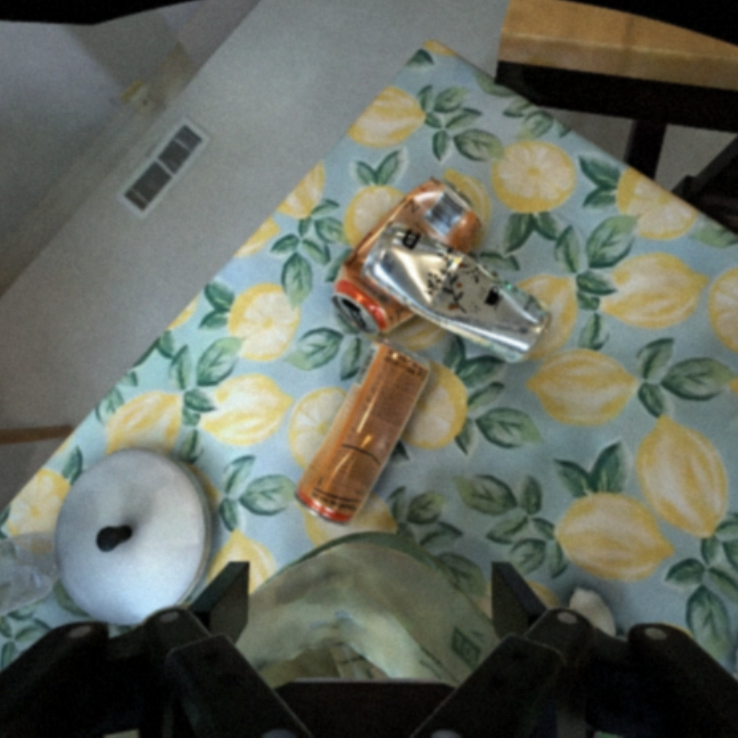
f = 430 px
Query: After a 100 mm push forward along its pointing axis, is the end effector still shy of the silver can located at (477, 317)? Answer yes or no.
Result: Yes.
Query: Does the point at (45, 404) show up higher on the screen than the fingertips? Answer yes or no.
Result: Yes.
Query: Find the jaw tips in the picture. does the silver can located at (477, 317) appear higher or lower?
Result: Higher.
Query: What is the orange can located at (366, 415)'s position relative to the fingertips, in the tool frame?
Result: Left by 6 mm; up by 49 mm; forward by 178 mm.
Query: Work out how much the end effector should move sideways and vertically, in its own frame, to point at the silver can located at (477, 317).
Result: Right by 82 mm; up by 127 mm.
